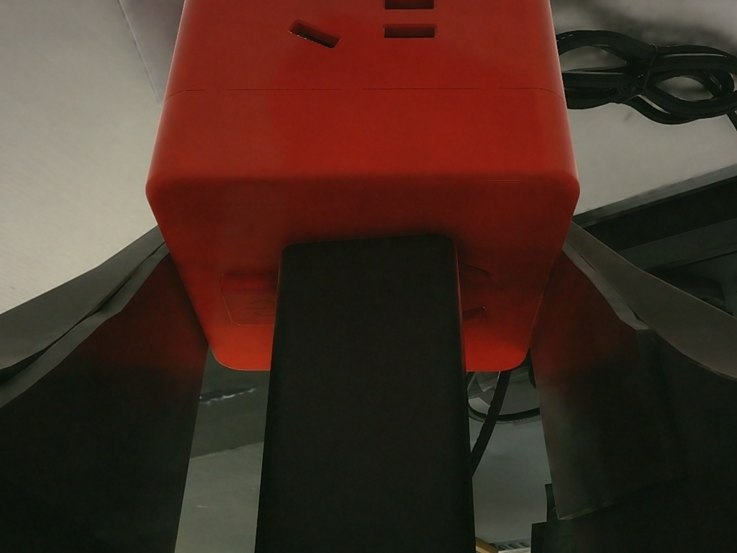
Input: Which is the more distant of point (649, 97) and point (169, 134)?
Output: point (649, 97)
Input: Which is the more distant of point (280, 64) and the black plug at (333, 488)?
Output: point (280, 64)
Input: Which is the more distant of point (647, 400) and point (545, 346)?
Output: point (545, 346)
